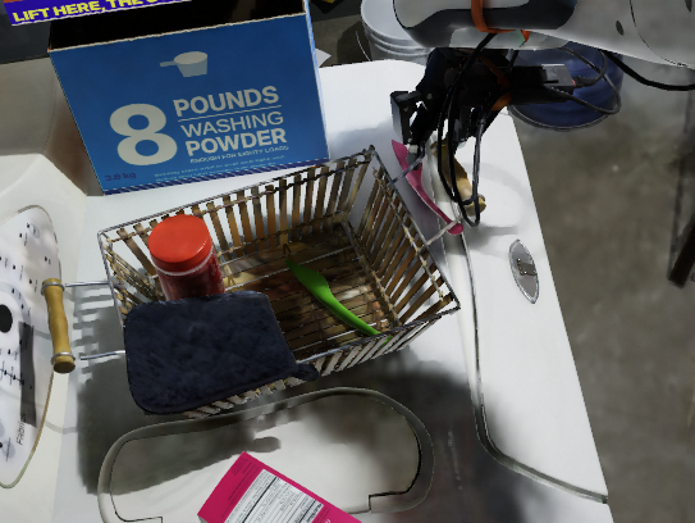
Question: Answer this for the image: pixel x=373, y=44 closer to the camera than pixel x=359, y=272? Reply YES or NO.
Answer: NO

Question: Answer this for the image: the dark blue cloth at pixel x=214, y=337 closer to the camera than pixel x=278, y=167? Reply YES or NO.
Answer: YES

Question: Answer this for the image: the white appliance at pixel x=503, y=264 closer to the camera than pixel x=506, y=33? Reply YES or NO.
Answer: NO

Question: Answer this for the image: pixel x=668, y=181 closer to the camera than pixel x=411, y=145? Reply YES or NO.
Answer: NO

Question: distance camera the detergent box at pixel x=149, y=50
Answer: 1.20 m

Question: What's the depth to the basket at pixel x=365, y=278?
Answer: 1.25 m

